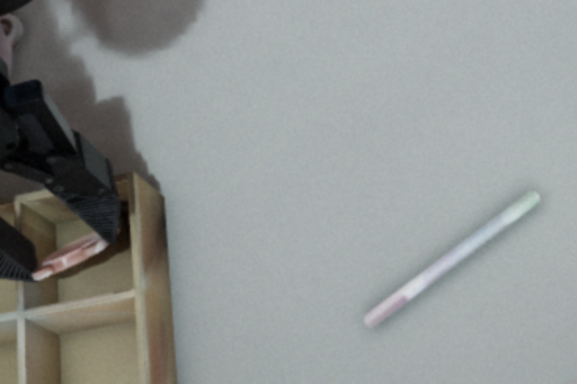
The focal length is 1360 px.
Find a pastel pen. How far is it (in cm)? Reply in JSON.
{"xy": [463, 251], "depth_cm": 79.7}
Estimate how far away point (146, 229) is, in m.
0.816
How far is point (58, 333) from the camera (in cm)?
82.9
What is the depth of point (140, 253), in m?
0.798
